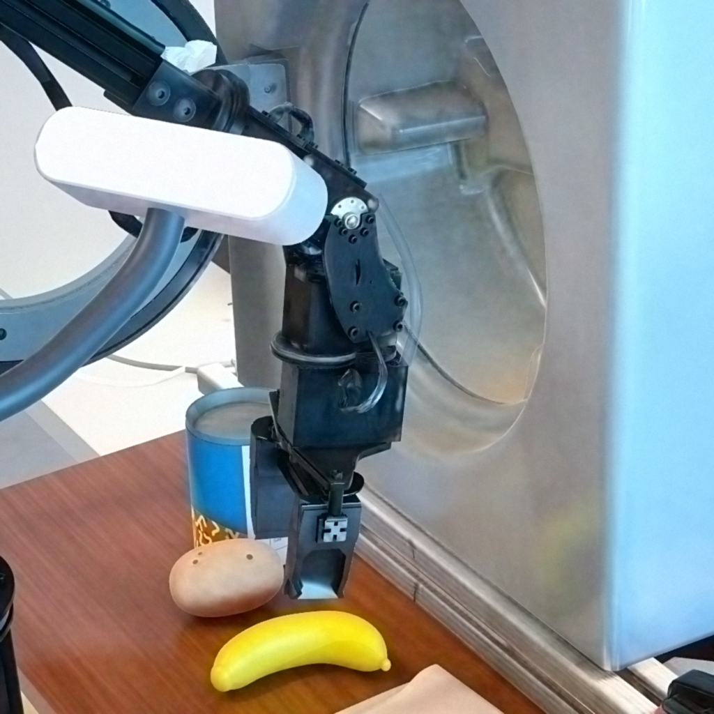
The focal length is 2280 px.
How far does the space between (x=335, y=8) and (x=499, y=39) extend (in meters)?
0.204

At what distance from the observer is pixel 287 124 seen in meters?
1.244

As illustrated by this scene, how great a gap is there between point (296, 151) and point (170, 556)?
377 millimetres

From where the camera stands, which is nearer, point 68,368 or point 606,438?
point 68,368

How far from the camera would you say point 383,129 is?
123.9cm

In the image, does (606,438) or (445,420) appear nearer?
(606,438)

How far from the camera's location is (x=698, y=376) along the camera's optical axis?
1.020m

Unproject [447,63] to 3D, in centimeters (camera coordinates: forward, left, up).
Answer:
(126.1, -5.0, 16.2)

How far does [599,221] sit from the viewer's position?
38.54 inches

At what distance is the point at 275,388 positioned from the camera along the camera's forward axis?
4.314 ft

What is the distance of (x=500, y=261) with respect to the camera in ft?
4.212

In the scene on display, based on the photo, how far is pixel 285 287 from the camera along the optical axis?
99.7 centimetres

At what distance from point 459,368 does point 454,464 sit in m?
0.091

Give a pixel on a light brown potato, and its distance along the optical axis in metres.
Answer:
(245, 582), 1.184 metres

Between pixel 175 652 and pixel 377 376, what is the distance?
24.7 cm

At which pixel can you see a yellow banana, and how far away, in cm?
(308, 646), 114.3 cm

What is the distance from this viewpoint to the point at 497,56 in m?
1.018

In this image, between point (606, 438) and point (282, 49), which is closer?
point (606, 438)

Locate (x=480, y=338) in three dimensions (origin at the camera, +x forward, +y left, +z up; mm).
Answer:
(1247, -67, 10)
